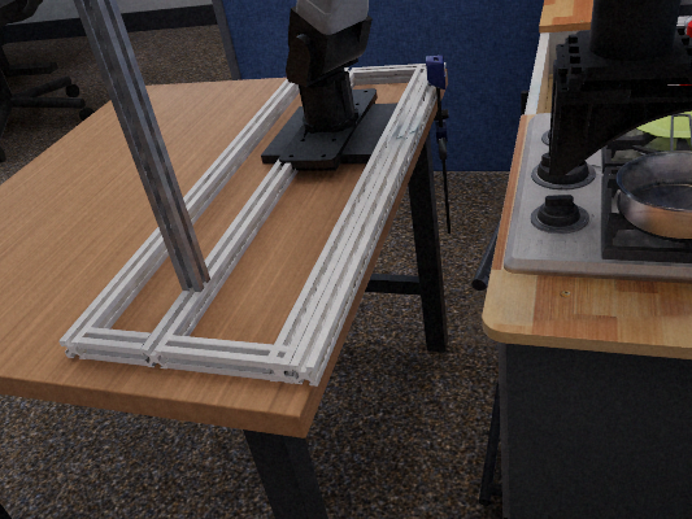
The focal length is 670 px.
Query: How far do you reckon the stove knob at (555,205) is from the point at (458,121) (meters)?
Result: 1.099 metres.
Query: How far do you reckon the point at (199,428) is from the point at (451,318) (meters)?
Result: 0.526 metres.
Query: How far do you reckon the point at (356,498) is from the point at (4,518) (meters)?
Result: 0.495 metres.
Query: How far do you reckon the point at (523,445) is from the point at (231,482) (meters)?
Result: 0.591 metres.
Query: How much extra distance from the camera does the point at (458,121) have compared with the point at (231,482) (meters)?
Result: 0.562 metres.
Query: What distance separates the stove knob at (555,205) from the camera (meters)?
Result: 0.591 metres.
